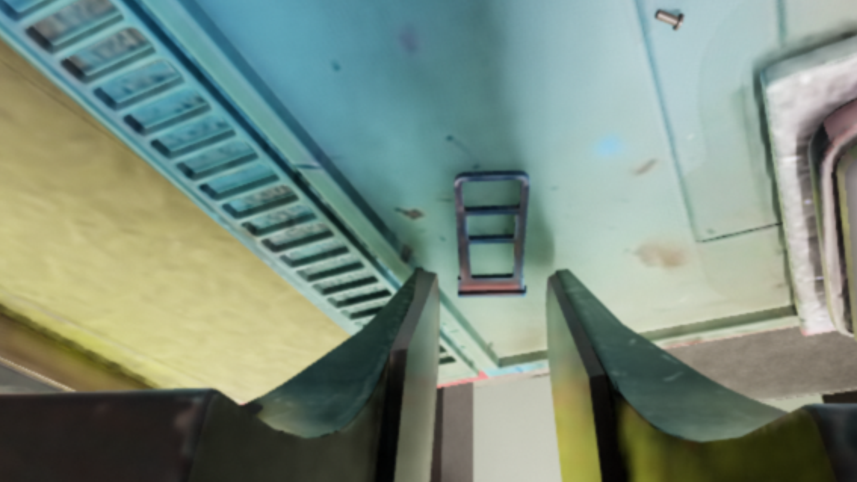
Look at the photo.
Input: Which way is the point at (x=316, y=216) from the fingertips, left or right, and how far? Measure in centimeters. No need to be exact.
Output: Left 4 centimeters
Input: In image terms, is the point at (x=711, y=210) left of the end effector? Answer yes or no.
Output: No
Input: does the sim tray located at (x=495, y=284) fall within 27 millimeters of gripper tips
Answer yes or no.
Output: Yes
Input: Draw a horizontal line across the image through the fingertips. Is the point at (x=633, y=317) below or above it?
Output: Below
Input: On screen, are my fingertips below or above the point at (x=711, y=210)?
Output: Below
